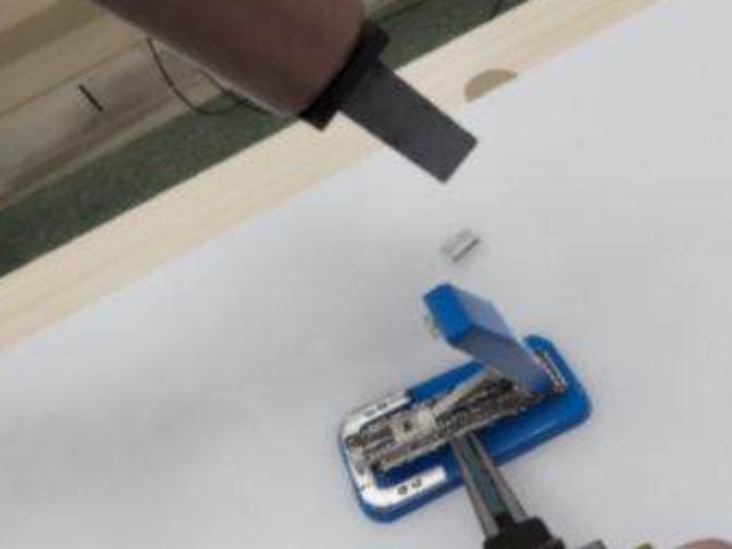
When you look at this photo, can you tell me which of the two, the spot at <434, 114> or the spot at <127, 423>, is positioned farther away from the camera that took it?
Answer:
The spot at <127, 423> is further.
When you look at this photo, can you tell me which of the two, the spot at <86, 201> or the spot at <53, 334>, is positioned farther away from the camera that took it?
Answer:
The spot at <86, 201> is further.
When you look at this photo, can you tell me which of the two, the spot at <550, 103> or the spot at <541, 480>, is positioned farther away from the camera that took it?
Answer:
The spot at <550, 103> is further.
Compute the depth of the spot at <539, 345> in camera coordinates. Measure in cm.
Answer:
That's 34.5 centimeters.
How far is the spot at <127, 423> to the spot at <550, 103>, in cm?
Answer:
About 38.0 centimeters.
